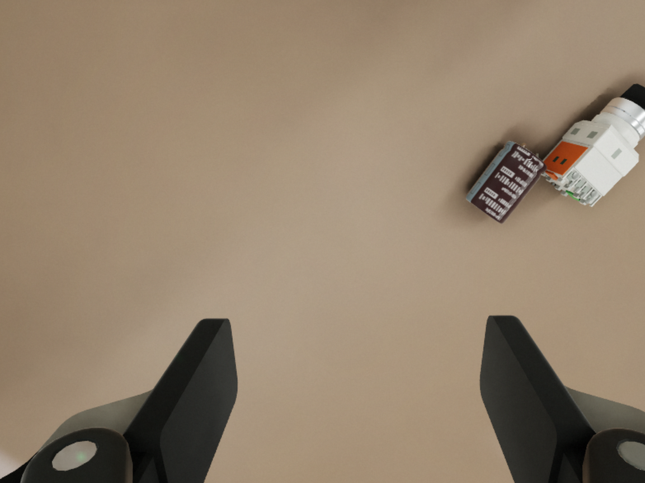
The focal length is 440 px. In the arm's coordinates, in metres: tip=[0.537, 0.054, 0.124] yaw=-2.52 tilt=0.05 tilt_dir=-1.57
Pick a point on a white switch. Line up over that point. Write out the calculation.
White switch: pixel (611, 146)
Where the gripper would land: (350, 190)
Error right in the picture ≈ 0.149 m
Error up in the picture ≈ 0.031 m
Picture right, in the arm's axes = (cos(yaw), sin(yaw)) = (cos(-2.52), sin(-2.52)) = (-0.813, -0.582)
Picture up, in the arm's axes = (-sin(yaw), cos(yaw)) = (0.582, -0.813)
Move = error right × picture right + error up × picture up = 0.149 × (-0.813, -0.582) + 0.031 × (0.582, -0.813) = (-0.103, -0.112) m
Goal = tip + move = (0.537, 0.054) + (-0.103, -0.112) = (0.434, -0.058) m
Distance to move = √((-0.103)² + (-0.112)²) = 0.152 m
Already lined up (within 0.02 m)? 0.152 ≥ 0.02, so no
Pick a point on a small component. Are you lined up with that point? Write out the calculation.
Small component: pixel (503, 200)
Where the gripper would land: (350, 190)
Error right in the picture ≈ 0.093 m
Error up in the picture ≈ -0.001 m
Picture right, in the arm's axes = (cos(yaw), sin(yaw)) = (cos(-2.52), sin(-2.52)) = (-0.813, -0.582)
Picture up, in the arm's axes = (-sin(yaw), cos(yaw)) = (0.582, -0.813)
Move = error right × picture right + error up × picture up = 0.093 × (-0.813, -0.582) + (-0.001) × (0.582, -0.813) = (-0.076, -0.053) m
Goal = tip + move = (0.537, 0.054) + (-0.076, -0.053) = (0.461, 0.001) m
Distance to move = √((-0.076)² + (-0.053)²) = 0.093 m
Lined up (within 0.02 m)? 0.093 ≥ 0.02, so no
